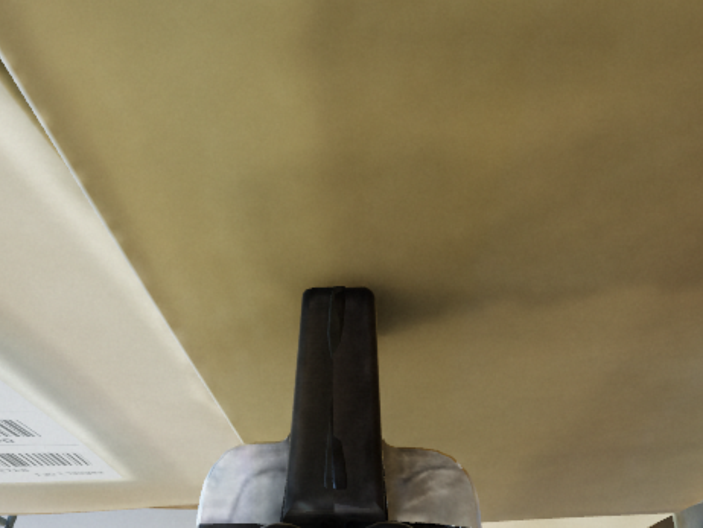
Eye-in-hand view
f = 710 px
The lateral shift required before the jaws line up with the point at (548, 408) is 51 millimetres to the right.
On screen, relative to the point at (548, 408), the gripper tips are higher.
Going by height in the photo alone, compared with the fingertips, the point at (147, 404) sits lower.
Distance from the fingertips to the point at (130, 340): 52 millimetres.
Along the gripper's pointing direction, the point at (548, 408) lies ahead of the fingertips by 14 millimetres.
